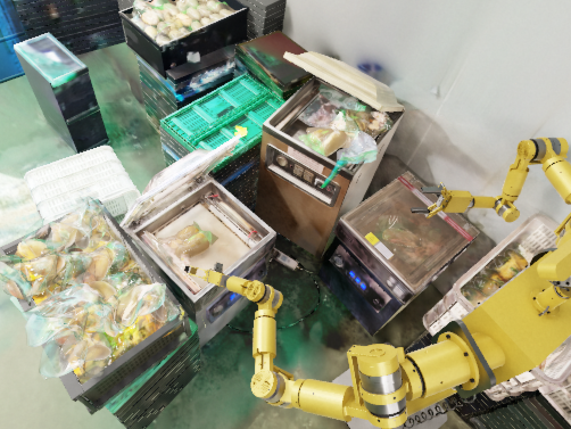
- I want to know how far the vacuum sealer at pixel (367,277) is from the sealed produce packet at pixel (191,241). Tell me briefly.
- ~2.7 feet
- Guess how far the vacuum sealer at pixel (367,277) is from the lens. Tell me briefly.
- Roughly 6.4 feet.
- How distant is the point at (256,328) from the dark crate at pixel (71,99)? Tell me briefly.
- I'd say 6.3 feet.
